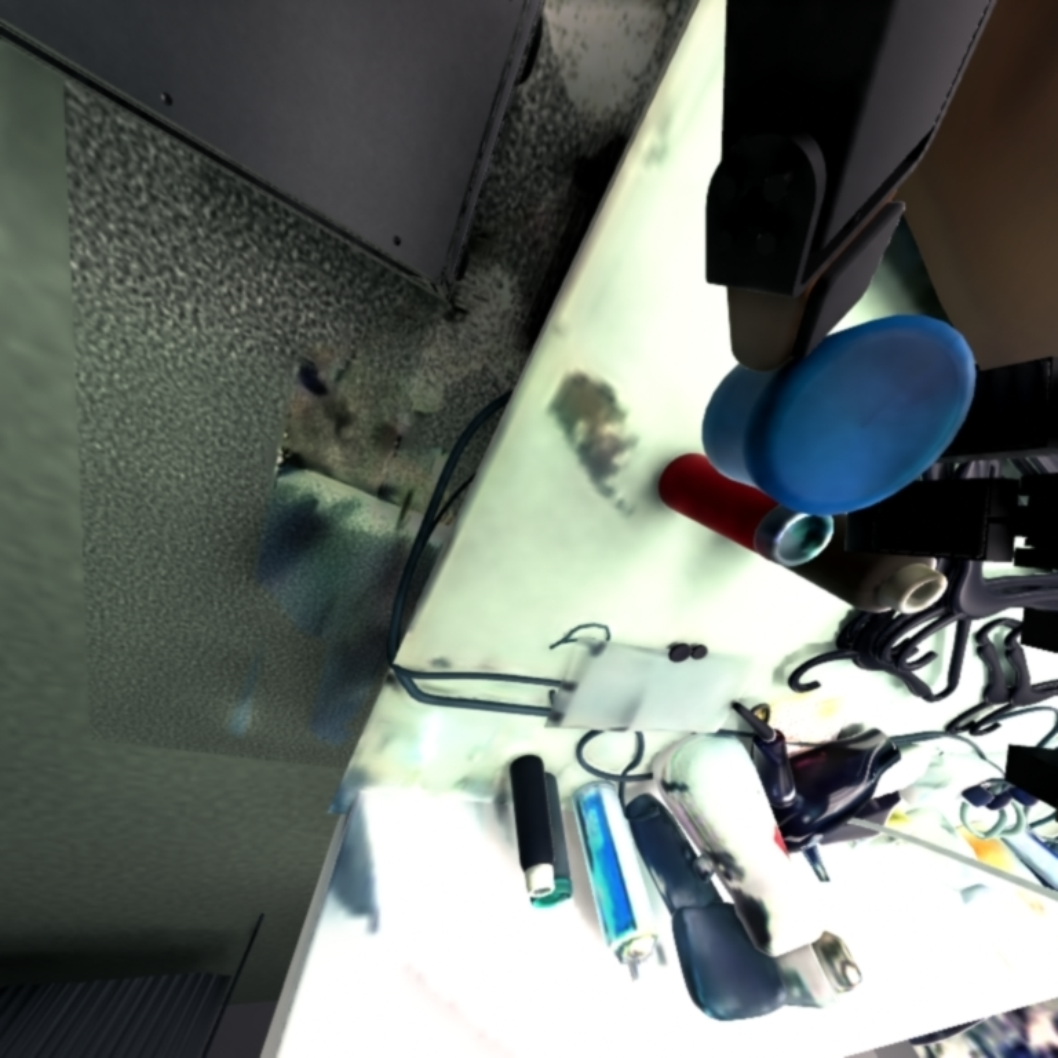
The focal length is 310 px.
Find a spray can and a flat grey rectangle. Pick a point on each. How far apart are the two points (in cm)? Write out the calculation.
Spray can: at (619, 879), depth: about 31.8 cm
Flat grey rectangle: at (703, 706), depth: about 33.7 cm
Offset in the image plane: about 19.5 cm
Depth offset = 33.7 - 31.8 = 1.9 cm
Distance = sqrt(offset in the image plane^2 + depth offset^2) = sqrt(19.5^2 + 1.9^2) = 19.6 cm
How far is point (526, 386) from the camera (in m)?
0.182
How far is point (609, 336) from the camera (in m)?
0.177
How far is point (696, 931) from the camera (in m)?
0.302
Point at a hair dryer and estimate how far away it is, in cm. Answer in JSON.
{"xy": [832, 787], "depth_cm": 38.6}
